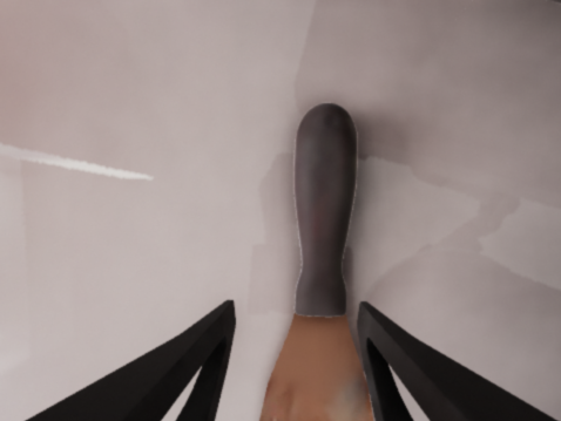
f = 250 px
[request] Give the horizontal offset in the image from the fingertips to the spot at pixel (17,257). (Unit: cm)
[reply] Estimate: 16.3 cm to the left.
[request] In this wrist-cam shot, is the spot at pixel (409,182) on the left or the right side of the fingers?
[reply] right
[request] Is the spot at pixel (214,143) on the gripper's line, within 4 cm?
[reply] No
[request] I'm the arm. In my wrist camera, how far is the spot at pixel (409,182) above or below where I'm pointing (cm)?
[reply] Around 4.7 cm up, I think.
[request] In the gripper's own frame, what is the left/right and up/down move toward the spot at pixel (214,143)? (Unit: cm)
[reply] Go 4.6 cm to the left and 6.7 cm up.
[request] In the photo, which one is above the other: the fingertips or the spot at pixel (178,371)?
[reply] In the photo, the fingertips are above the spot at pixel (178,371).
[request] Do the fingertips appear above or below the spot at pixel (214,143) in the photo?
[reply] In the photo, the fingertips are below the spot at pixel (214,143).
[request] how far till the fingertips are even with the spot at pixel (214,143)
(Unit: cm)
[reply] Estimated 5.9 cm.
